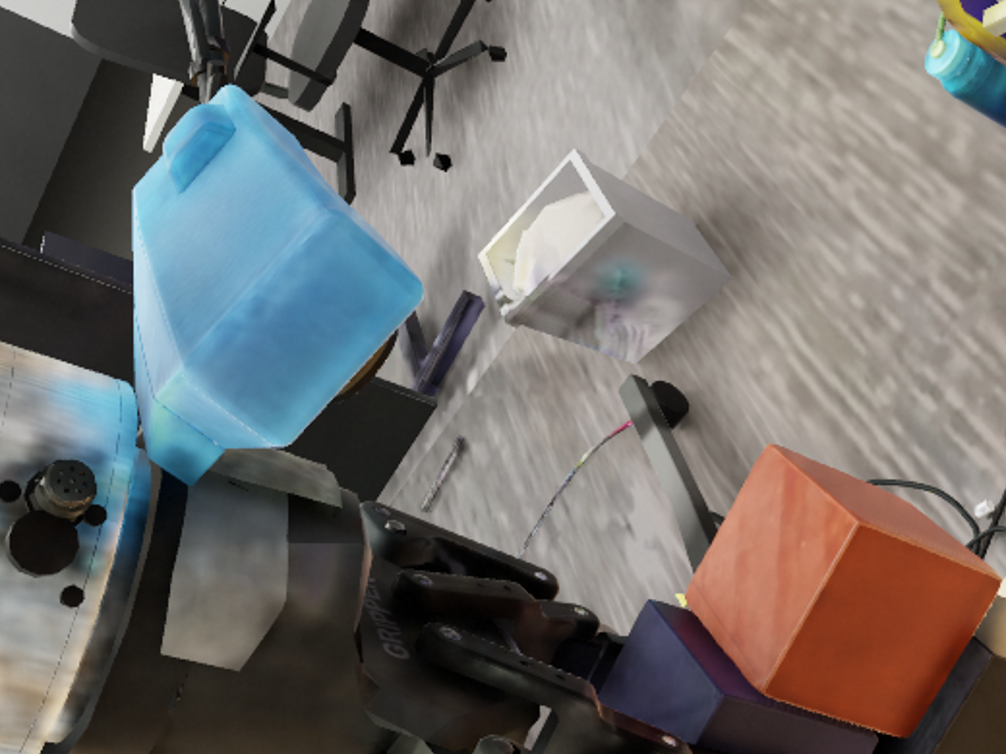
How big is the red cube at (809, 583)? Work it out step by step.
Physical size ≈ 6.9 cm
Edge pixels: (717, 533), (955, 663)
Size in pixels = √((955 - 717)² + (663 - 533)²) = 271 px
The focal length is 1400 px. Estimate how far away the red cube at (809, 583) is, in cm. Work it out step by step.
Distance = focal length × physical size / size in pixels = 1400 × 6.9 / 271 = 35.6 cm
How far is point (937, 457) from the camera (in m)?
2.052
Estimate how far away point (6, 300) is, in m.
1.259
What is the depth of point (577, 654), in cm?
37.3
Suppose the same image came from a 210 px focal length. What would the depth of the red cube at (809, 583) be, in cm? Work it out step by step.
Distance = focal length × physical size / size in pixels = 210 × 6.9 / 271 = 5.3 cm
